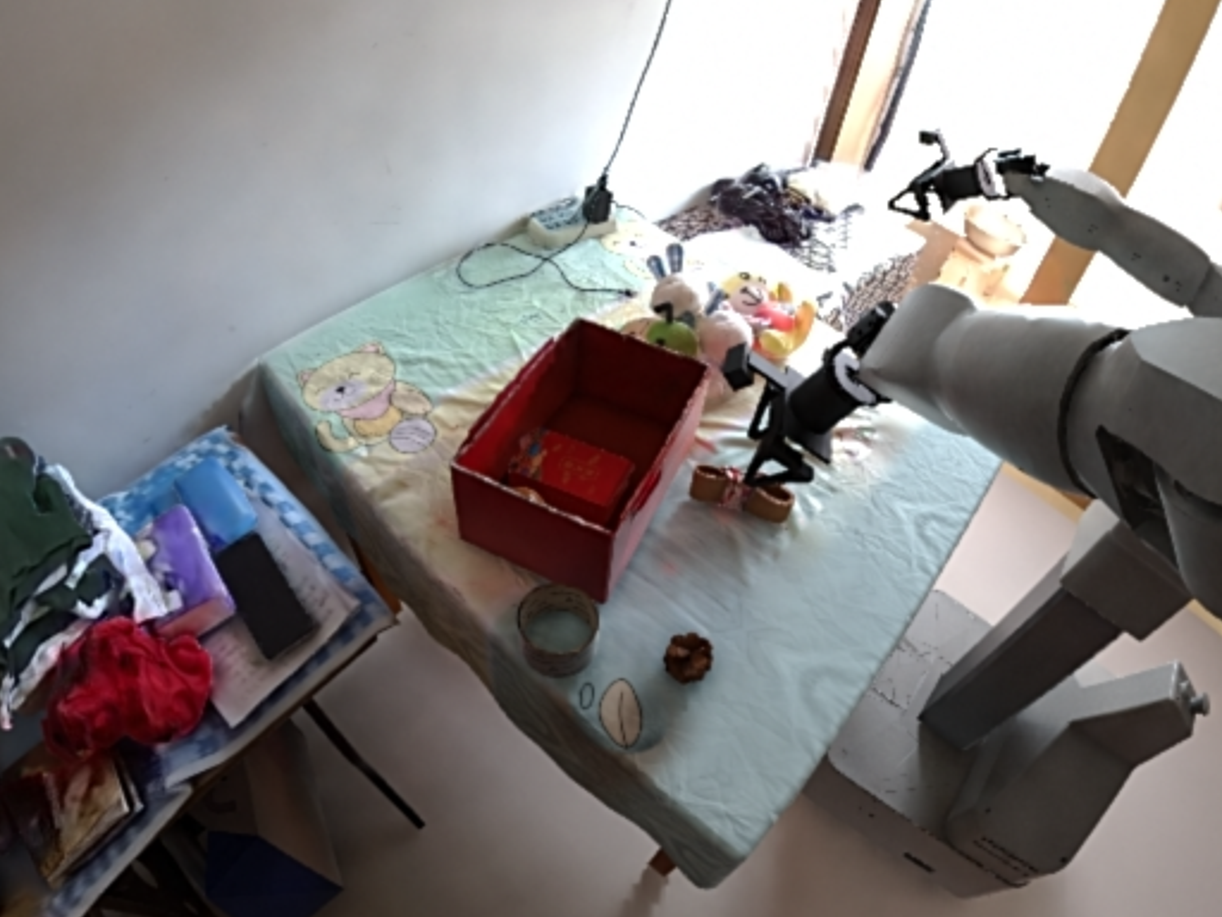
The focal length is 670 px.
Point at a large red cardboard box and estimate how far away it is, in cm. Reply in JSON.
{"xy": [605, 390], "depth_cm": 86.0}
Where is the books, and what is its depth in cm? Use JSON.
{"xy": [65, 820], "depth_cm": 36.9}
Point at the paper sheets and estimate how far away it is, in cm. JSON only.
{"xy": [242, 672], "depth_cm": 54.4}
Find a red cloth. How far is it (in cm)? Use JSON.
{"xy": [130, 700], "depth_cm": 43.4}
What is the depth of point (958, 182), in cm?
92.6
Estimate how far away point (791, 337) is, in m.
0.974
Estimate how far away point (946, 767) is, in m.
1.134
